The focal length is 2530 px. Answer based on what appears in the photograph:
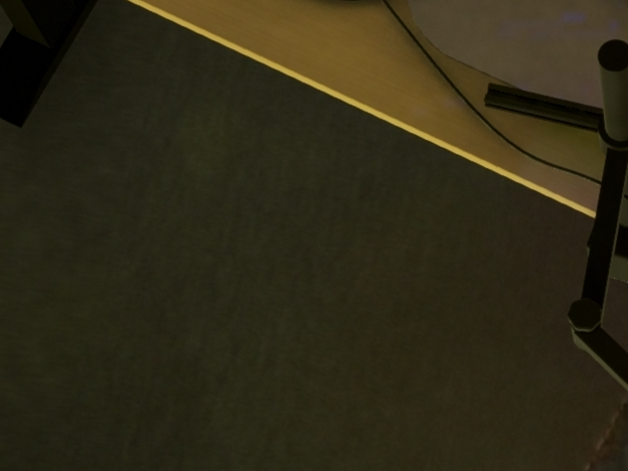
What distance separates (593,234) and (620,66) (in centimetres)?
19.6

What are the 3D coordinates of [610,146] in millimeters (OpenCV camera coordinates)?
(261, -79, 2241)

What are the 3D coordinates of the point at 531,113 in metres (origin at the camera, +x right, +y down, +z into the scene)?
(0.217, -0.122, 2.525)

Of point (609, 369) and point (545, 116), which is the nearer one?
point (609, 369)

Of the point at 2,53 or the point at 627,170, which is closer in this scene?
the point at 627,170

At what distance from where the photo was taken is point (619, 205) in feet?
7.31

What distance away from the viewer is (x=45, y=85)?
353.2 centimetres

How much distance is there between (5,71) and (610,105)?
1.53 meters

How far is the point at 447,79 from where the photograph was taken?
8.379 ft

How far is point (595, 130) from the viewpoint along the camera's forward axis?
2.52 meters

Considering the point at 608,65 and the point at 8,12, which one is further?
the point at 8,12

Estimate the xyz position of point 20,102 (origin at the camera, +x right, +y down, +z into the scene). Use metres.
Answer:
(-0.409, -0.186, 3.518)

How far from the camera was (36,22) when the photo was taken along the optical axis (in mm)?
3438

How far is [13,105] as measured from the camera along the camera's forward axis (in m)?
3.52

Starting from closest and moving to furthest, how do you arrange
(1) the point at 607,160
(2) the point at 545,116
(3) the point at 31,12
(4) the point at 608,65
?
(4) the point at 608,65 → (1) the point at 607,160 → (2) the point at 545,116 → (3) the point at 31,12

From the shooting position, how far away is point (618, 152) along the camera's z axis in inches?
88.34

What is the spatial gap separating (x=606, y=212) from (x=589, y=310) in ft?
0.37

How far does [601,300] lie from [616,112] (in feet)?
0.54

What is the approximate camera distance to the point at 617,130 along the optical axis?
2.21 meters

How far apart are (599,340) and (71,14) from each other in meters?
1.54

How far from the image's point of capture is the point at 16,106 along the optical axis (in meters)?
3.52

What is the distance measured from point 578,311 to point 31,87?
1517 mm

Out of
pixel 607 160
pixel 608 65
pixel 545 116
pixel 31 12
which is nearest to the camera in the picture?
pixel 608 65
